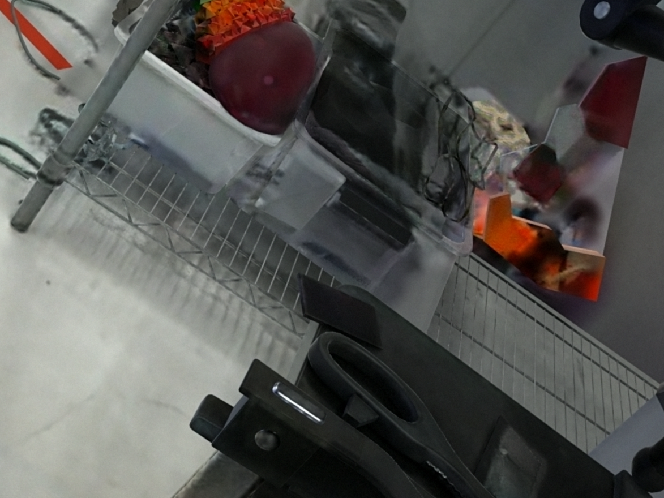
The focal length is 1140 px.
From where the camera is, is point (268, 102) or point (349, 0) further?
point (349, 0)

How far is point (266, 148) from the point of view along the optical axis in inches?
64.36

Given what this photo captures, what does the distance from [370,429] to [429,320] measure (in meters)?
1.22

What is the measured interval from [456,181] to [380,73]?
24.7 cm

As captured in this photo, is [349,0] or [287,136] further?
[349,0]

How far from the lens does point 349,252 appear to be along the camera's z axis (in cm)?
161.9

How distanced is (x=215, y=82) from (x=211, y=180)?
0.14 meters

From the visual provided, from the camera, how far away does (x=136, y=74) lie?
1.50 metres

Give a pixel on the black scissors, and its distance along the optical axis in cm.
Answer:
(445, 466), 43.8 cm

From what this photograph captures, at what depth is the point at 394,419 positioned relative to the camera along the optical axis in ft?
1.43

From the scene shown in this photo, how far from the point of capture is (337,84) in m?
1.85

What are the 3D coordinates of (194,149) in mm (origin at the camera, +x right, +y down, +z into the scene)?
(-185, -134, 1538)

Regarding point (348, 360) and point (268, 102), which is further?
point (268, 102)

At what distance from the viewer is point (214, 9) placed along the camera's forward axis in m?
1.60

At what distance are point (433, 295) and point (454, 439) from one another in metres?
1.17

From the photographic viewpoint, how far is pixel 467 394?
502 mm

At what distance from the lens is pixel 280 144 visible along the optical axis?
160.4cm

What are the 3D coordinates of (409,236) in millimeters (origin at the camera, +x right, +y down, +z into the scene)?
(106, -17, 1562)
